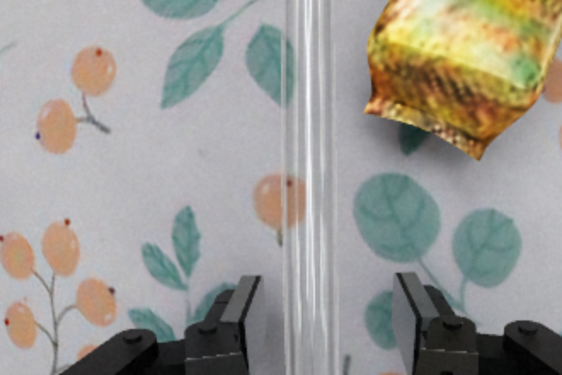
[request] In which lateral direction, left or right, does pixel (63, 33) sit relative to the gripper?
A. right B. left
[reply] B
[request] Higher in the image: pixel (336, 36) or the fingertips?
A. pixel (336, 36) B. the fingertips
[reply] A
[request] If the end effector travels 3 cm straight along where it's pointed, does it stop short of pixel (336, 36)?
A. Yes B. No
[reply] A
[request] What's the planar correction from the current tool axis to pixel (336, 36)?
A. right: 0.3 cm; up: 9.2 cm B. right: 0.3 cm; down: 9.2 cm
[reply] A
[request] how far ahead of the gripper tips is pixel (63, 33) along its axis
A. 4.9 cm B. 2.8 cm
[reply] A
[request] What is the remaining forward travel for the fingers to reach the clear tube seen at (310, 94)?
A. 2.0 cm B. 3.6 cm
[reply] A
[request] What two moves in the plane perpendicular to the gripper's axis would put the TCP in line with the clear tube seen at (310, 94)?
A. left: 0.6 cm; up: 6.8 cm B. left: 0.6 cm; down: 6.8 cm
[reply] A
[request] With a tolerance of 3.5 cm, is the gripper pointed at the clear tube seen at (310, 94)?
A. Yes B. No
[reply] B
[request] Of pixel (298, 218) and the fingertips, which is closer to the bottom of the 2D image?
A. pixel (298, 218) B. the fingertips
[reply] B
